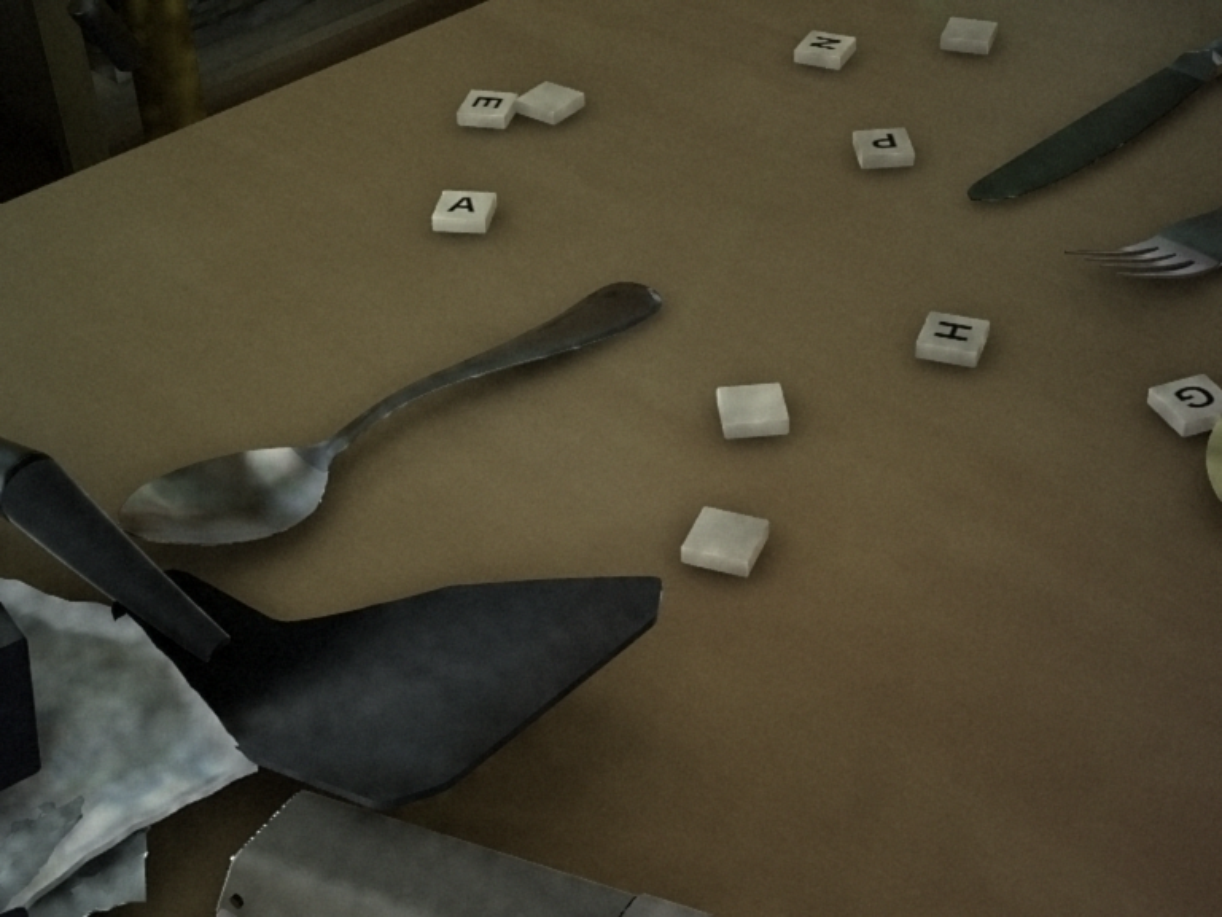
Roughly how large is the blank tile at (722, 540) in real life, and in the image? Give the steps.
Physical span ≈ 2.0 cm
Opposite edges: (688, 533), (760, 549)
Span in the image = √((760 − 688)² + (549 − 533)²) = 74 px
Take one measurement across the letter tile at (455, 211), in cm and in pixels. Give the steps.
Physical span ≈ 2.0 cm
Opposite edges: (434, 210), (494, 213)
Span in the image = √((494 − 434)² + (213 − 210)²) = 60 px
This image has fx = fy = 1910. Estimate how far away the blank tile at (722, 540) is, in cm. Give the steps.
Distance = focal length × physical span ÷ span in the image = 1910 × 2.0 ÷ 74 = 51.6 cm
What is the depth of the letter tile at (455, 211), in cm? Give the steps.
Distance = focal length × physical span ÷ span in the image = 1910 × 2.0 ÷ 60 = 63.7 cm
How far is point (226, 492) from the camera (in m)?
0.54
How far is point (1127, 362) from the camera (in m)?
0.58
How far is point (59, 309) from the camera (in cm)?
62.3
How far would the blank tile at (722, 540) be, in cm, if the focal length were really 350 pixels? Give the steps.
Distance = focal length × physical span ÷ span in the image = 350 × 2.0 ÷ 74 = 9.5 cm
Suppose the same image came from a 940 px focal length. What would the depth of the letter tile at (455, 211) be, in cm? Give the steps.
Distance = focal length × physical span ÷ span in the image = 940 × 2.0 ÷ 60 = 31.3 cm
